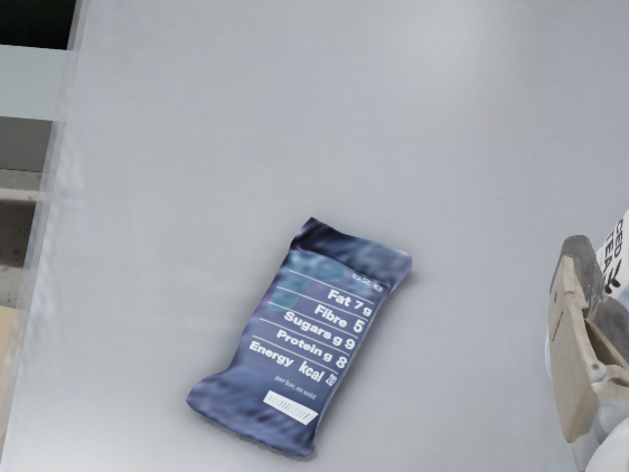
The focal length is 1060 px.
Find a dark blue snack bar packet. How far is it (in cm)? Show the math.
Location: (288, 397)
Edges: (244, 435), (351, 236)
Apparent size = √((351 − 244)² + (435 − 236)²) = 226 px
Real size ≈ 12.2 cm
Depth = focal length × real size ÷ apparent size = 1060 × 12.2 ÷ 226 = 57.2 cm
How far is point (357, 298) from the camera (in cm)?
55.9
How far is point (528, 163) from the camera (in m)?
0.605
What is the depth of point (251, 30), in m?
0.638
